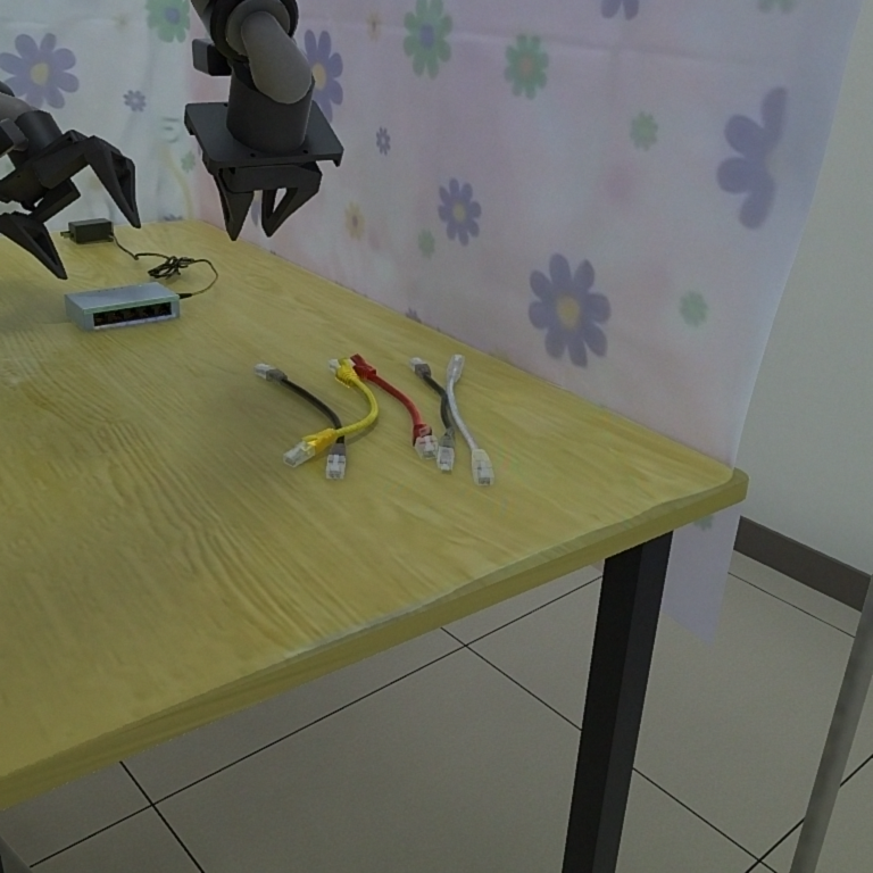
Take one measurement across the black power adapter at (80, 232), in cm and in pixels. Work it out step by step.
True size ~ 6.8 cm
Edge pixels: (60, 234), (113, 229)
Size in pixels = sqrt((113 - 60)**2 + (234 - 229)**2) = 53 px
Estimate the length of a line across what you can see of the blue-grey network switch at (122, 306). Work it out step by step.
True size ~ 11.2 cm
Edge pixels: (66, 314), (178, 299)
Size in pixels = sqrt((178 - 66)**2 + (314 - 299)**2) = 113 px
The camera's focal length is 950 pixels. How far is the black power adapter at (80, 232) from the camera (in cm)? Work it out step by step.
Distance from the camera = focal length * true size / size in pixels = 950 * 6.8 / 53 = 121.9 cm
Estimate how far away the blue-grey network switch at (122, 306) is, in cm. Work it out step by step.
Distance from the camera = focal length * true size / size in pixels = 950 * 11.2 / 113 = 94.2 cm
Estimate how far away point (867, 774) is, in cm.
146.5
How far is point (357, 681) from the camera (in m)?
1.611
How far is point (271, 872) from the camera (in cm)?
125.5
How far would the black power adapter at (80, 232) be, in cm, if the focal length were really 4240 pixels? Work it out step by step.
Distance from the camera = focal length * true size / size in pixels = 4240 * 6.8 / 53 = 544.0 cm
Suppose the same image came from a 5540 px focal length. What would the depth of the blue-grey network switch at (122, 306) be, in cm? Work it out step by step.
Distance from the camera = focal length * true size / size in pixels = 5540 * 11.2 / 113 = 549.1 cm
